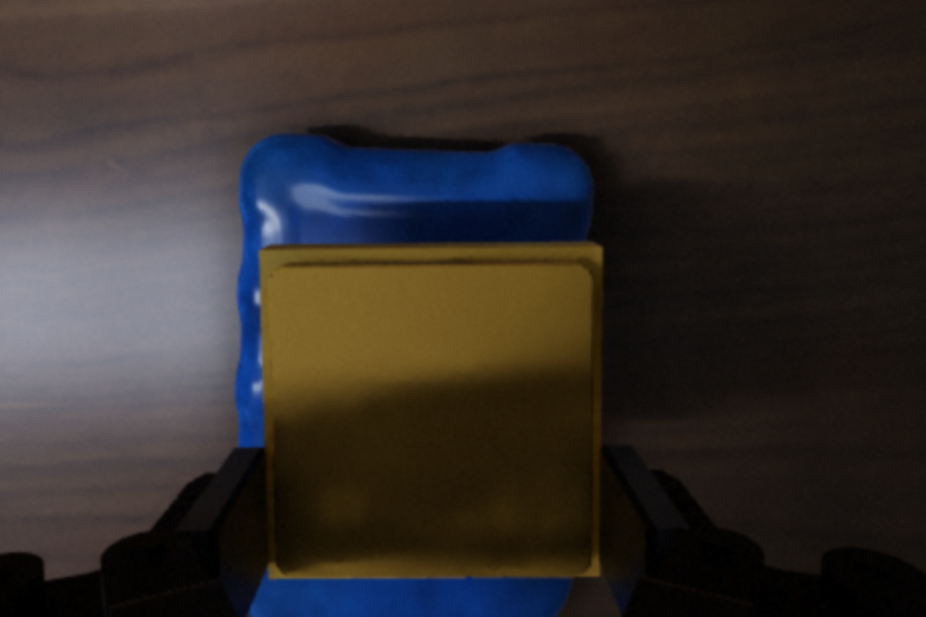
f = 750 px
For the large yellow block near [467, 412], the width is 6.1 cm.
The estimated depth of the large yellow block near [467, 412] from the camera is 13.6 cm.
